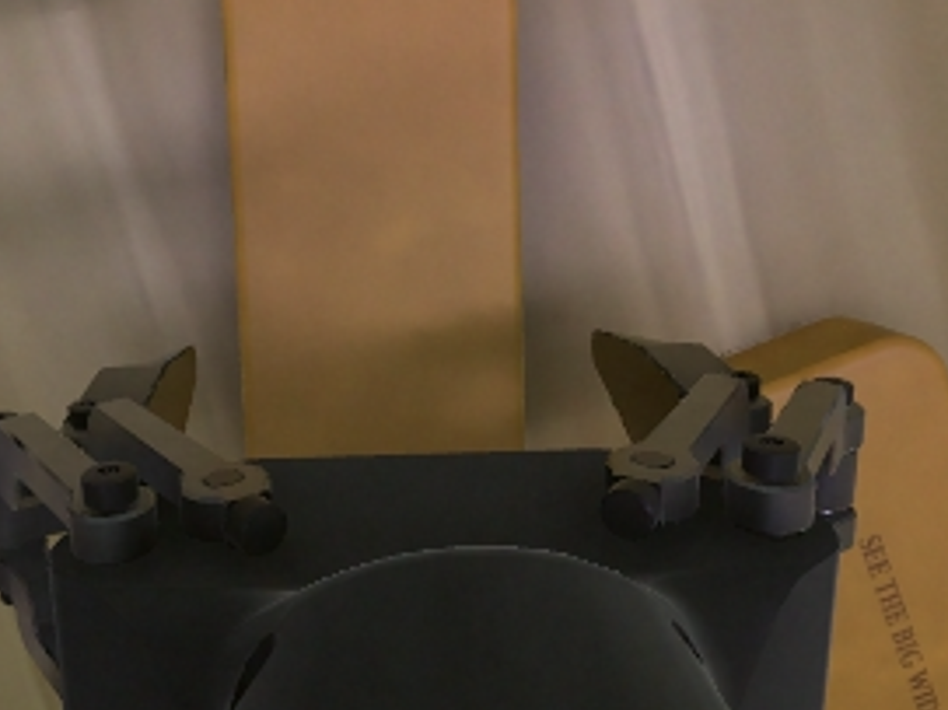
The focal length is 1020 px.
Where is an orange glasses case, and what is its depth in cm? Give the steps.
Pixel: (323, 71)
Edges: (231, 193), (521, 184)
Size in the image = sqrt((521 - 231)**2 + (193 - 184)**2) = 290 px
Actual size ~ 6.6 cm
Depth = focal length * actual size / size in the image = 1020 * 6.6 / 290 = 23.2 cm
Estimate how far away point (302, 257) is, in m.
0.234
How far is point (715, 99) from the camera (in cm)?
26.6
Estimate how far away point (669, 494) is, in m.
0.119
